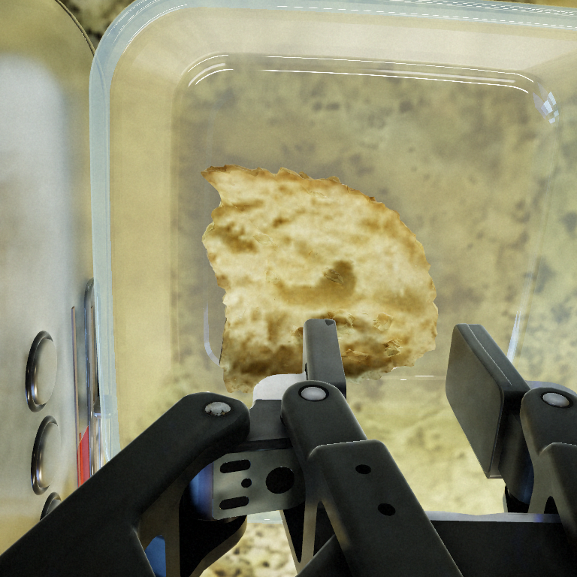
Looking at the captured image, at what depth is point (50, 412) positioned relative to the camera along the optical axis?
171 millimetres

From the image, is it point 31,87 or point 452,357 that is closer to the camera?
point 31,87

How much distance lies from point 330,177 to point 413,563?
0.166 meters

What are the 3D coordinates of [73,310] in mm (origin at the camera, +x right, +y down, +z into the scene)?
(-61, 6, 185)

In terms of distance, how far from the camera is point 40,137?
0.151 metres

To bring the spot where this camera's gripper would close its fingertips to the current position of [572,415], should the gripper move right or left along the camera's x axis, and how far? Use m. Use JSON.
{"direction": "right", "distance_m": 0.026}

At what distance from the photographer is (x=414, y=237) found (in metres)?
0.227

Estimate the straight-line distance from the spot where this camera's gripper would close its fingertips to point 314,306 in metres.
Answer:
0.069

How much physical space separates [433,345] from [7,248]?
15.5 centimetres

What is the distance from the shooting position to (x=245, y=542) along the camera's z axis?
0.293 m

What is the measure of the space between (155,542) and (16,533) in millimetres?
67

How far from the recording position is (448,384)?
0.560 feet

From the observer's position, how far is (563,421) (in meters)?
0.118

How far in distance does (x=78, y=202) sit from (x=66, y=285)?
2.4 cm

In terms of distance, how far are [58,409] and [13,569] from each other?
0.334ft

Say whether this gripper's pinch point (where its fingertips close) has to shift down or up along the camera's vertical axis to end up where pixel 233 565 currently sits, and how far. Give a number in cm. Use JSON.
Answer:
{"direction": "down", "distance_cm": 10.8}

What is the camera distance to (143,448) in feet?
0.344

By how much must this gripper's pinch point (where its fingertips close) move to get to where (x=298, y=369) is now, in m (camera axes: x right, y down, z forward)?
(-0.023, 0.013, 0.075)

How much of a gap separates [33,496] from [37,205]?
0.234 feet

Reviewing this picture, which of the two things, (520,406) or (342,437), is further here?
(520,406)

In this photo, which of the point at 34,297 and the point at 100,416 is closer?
the point at 34,297

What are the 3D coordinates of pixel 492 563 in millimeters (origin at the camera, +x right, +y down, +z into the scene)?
(27, 37, 88)

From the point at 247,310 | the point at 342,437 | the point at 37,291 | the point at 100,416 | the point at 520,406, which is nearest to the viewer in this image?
the point at 342,437

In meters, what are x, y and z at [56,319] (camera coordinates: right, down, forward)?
(-0.061, 0.008, 0.172)

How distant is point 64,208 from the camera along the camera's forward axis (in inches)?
6.78

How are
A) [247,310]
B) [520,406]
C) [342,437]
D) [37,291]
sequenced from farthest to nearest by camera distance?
[247,310] > [37,291] > [520,406] > [342,437]

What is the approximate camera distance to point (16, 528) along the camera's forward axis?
0.150 metres
